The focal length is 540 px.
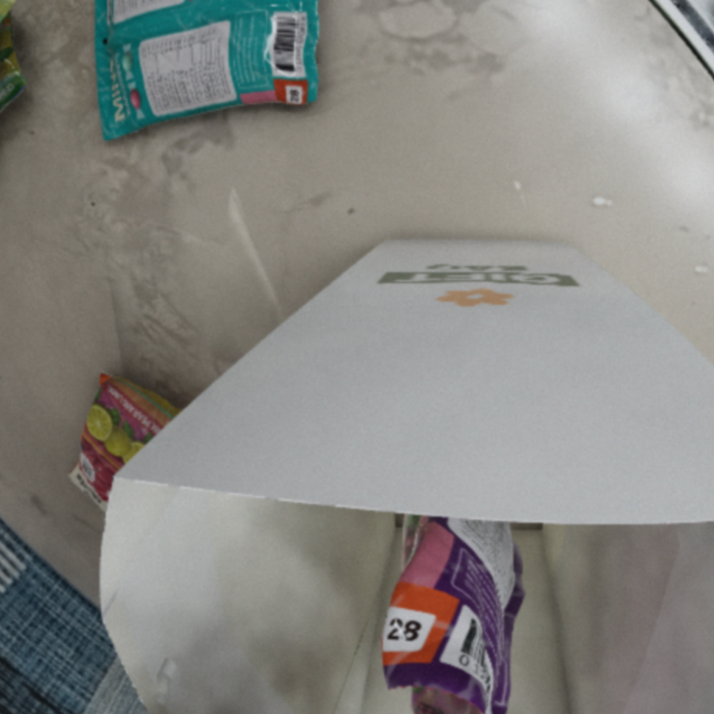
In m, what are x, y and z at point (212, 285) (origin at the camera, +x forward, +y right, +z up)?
(0.348, -0.096, 0.047)

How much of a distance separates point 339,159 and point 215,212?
0.087 meters

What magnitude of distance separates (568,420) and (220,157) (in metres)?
0.296

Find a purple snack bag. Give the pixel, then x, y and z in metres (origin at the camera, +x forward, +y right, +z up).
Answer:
(461, 633), at (0.109, 0.022, -0.062)

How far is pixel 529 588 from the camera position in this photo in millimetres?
311

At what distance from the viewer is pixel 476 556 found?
0.135m

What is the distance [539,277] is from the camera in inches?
7.52

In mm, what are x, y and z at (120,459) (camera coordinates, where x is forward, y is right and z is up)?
(371, -177, -73)

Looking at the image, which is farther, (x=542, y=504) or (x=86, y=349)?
(x=86, y=349)

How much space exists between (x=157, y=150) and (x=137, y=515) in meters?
0.294

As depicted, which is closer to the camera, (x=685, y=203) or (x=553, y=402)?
(x=553, y=402)

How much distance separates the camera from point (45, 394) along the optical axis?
405 mm

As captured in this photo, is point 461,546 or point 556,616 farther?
point 556,616

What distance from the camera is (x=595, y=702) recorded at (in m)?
0.187

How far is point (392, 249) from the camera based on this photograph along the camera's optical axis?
277 millimetres

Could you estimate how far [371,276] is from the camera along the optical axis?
20.6 cm

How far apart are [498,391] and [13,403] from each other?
0.464 m

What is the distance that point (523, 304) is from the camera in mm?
151
